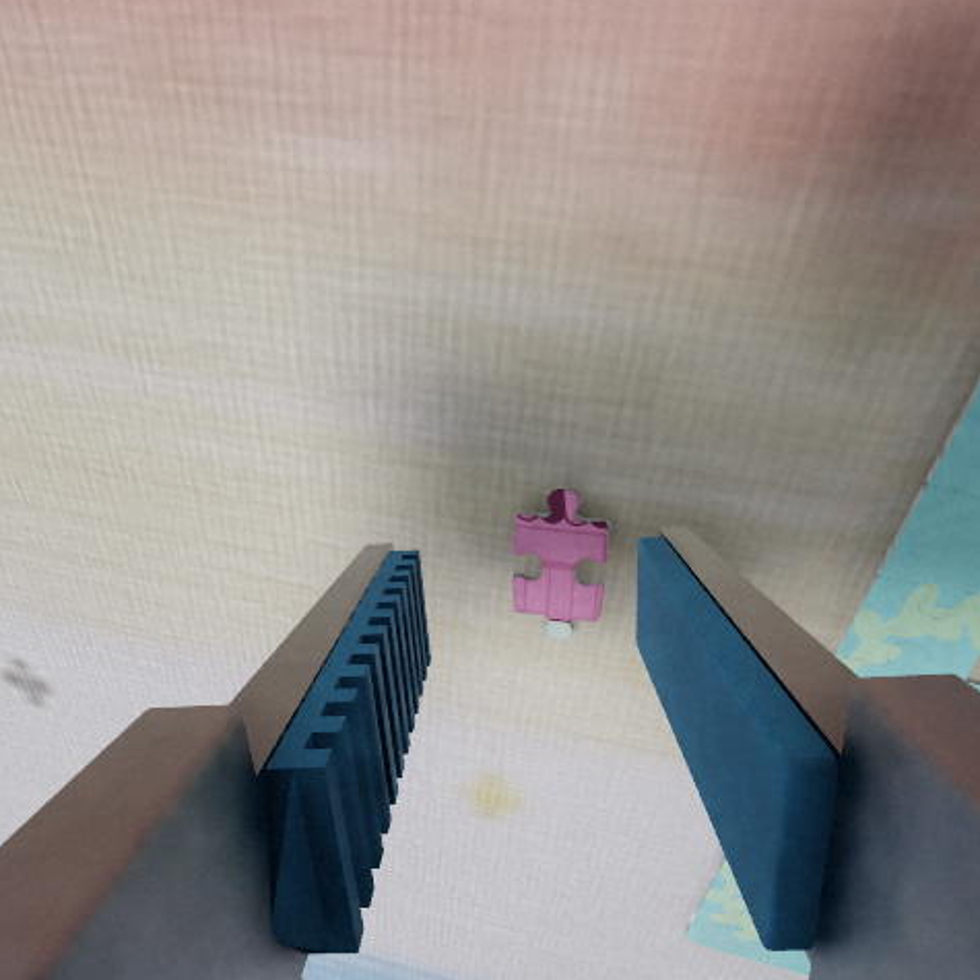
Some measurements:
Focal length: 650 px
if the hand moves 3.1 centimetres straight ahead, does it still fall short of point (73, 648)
Yes.
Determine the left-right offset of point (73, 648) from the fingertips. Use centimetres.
Left by 10.5 centimetres.
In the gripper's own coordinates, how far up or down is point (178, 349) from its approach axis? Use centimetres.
Up by 3.1 centimetres.
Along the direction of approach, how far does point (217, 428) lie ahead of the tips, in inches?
1.2 inches.
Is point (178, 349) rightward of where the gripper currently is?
No.
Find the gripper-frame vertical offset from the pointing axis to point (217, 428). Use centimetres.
Up by 1.9 centimetres.
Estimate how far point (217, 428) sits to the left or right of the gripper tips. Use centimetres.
Left by 5.3 centimetres.
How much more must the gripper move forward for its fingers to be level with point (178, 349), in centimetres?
2.9 centimetres.
